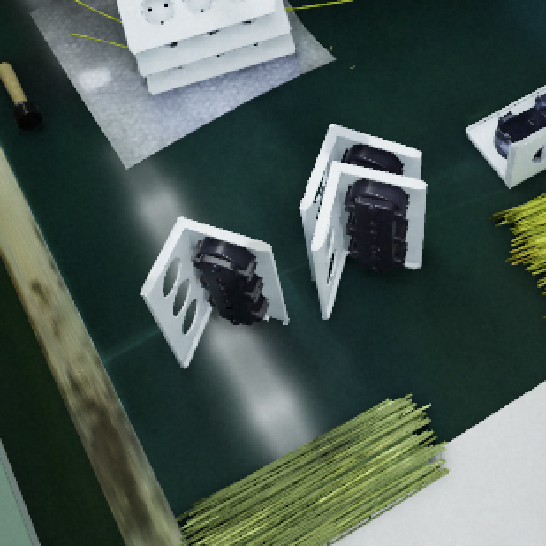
What's the camera depth reading for point (197, 412)? Approx. 95.7 cm
distance camera the yellow wires located at (258, 539) Approx. 88.0 cm
Point (179, 193) — depth? Approx. 107.0 cm
Looking at this photo, what's the depth of point (506, 433)? Approx. 91.7 cm
Say which is nearer to the lens: point (110, 64) or point (45, 467). Point (45, 467)
